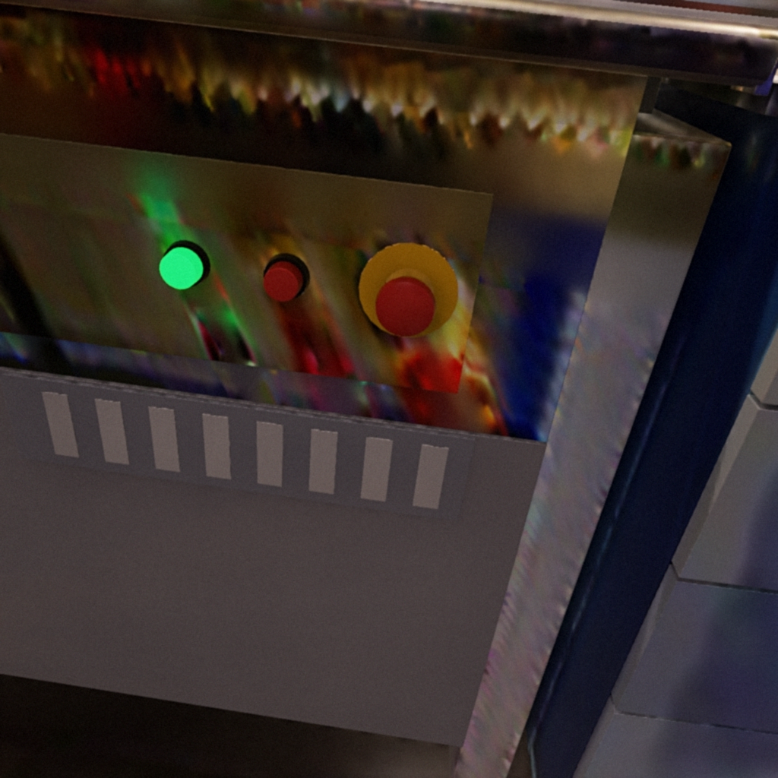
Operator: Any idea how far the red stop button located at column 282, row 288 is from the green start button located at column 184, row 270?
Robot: Best guess: 7.0 centimetres.
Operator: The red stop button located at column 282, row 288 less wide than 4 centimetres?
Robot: Yes
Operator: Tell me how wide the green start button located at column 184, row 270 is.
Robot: About 2.9 centimetres across.
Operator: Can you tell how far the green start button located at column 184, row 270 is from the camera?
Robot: Close to 44.1 centimetres.
